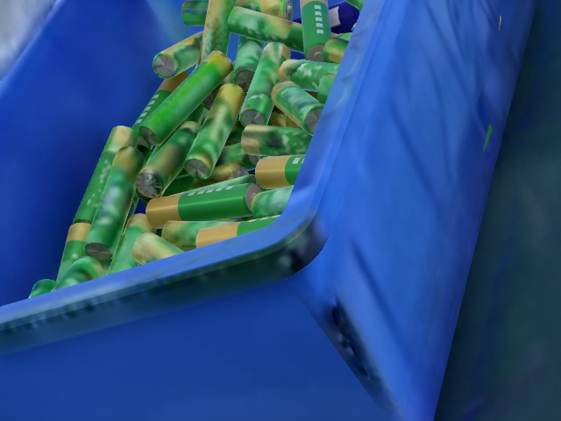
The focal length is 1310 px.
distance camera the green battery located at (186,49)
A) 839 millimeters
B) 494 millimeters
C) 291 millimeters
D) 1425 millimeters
B) 494 millimeters
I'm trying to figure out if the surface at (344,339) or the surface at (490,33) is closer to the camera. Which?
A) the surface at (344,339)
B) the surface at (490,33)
A) the surface at (344,339)
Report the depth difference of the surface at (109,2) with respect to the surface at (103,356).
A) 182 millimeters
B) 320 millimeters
A) 182 millimeters
